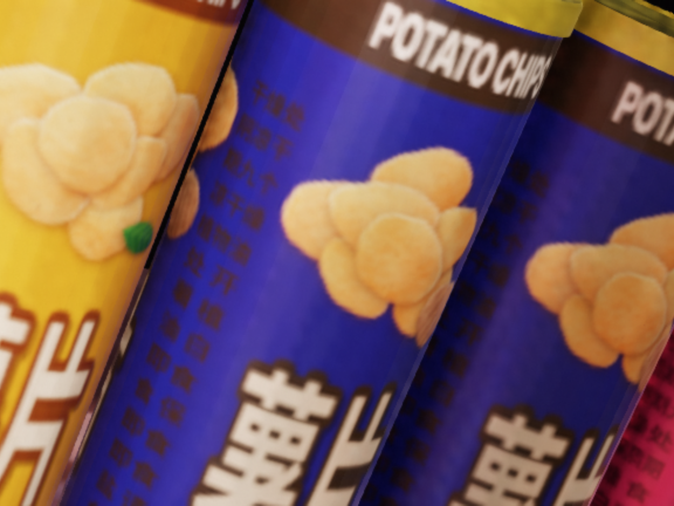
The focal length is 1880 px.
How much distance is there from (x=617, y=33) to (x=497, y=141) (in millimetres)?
43

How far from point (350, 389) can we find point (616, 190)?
0.081m

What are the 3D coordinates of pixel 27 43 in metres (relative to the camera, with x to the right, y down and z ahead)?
(-0.063, -0.043, 0.384)

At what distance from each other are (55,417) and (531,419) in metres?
0.121

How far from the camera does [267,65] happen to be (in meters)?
0.421

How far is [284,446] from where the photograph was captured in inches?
17.06

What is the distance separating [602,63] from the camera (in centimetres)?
44.7

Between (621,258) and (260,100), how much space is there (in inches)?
3.93

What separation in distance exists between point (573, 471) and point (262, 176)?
121 millimetres

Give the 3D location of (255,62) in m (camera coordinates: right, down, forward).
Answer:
(-0.018, -0.043, 0.425)

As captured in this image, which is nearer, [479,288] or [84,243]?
[84,243]

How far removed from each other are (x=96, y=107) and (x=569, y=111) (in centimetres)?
12.2

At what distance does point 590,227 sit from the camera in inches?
17.89

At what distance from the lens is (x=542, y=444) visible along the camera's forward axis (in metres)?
0.471

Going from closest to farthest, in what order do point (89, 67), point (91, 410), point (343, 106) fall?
1. point (89, 67)
2. point (343, 106)
3. point (91, 410)

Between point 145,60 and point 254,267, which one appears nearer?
point 145,60

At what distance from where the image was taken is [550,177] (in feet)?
1.492

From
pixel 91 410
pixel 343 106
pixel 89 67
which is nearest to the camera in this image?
pixel 89 67

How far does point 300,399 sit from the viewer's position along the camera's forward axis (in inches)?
16.92

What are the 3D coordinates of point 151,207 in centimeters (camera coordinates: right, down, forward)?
(-4.1, -1.0, 41.4)

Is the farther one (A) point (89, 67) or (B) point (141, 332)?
(B) point (141, 332)

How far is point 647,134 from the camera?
44.8 centimetres

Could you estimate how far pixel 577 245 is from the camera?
0.456 metres
